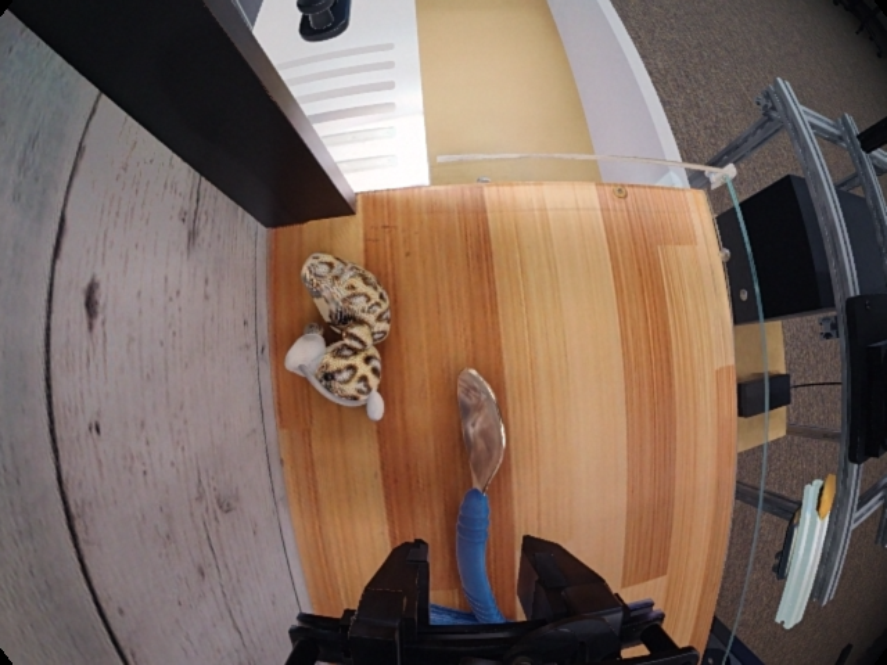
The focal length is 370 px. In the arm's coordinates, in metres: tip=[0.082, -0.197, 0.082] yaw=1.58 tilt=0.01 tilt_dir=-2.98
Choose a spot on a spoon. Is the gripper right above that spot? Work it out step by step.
Spoon: at (489, 442)
Spot straight below the gripper: (469, 544)
Gap right in the image ≈ 0.008 m
Gap up in the image ≈ 0.043 m
Image right, in the arm's axes = (cos(yaw), sin(yaw)) = (cos(1.58), sin(1.58)) = (-0.009, 1.000)
Image up, in the arm's axes = (-sin(yaw), cos(yaw)) = (-1.000, -0.009)
Move = gap right × image right + gap up × image up = 0.008 × (-0.009, 1.000) + 0.043 × (-1.000, -0.009) = (-0.043, 0.008) m
Goal = tip + move = (0.082, -0.197) + (-0.043, 0.008) = (0.039, -0.189) m
Distance to move = √((-0.043)² + 0.008²) = 0.044 m
Lined up (within 0.02 m)? 0.044 ≥ 0.02, so no
